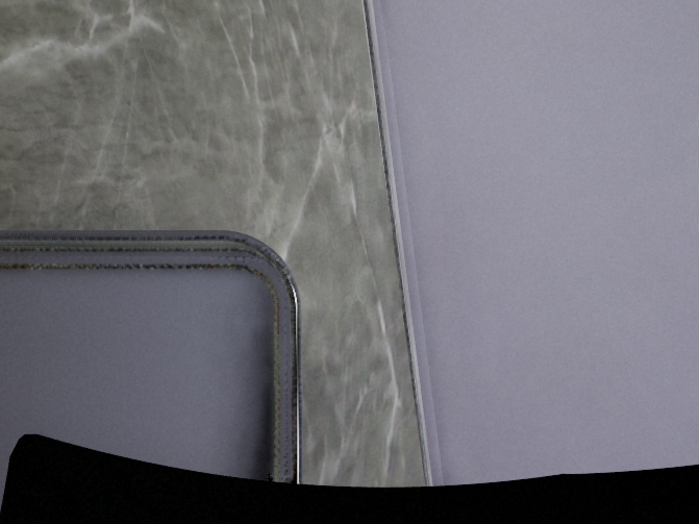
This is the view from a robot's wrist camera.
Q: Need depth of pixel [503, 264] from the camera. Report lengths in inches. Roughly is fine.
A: I'd say 22 in.
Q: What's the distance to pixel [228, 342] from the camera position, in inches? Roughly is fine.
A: Approximately 5 in.
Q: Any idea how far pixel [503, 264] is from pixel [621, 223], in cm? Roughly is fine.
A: Close to 12 cm.
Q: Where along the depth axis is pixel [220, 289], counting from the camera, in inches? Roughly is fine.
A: About 5 in from the camera.
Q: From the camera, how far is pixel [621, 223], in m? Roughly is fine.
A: Looks like 0.49 m.
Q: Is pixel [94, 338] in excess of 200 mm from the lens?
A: no
